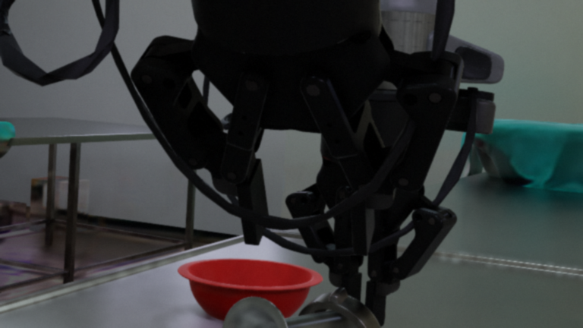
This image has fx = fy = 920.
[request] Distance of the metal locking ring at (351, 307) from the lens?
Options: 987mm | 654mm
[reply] 654mm
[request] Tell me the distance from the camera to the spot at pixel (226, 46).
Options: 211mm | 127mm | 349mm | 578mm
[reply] 349mm
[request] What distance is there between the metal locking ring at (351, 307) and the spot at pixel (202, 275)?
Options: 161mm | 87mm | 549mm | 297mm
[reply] 549mm
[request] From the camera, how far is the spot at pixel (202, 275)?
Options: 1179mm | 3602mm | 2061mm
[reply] 1179mm
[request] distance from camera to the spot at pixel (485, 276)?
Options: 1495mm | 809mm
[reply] 1495mm
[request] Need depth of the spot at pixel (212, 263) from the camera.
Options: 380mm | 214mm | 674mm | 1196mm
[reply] 1196mm
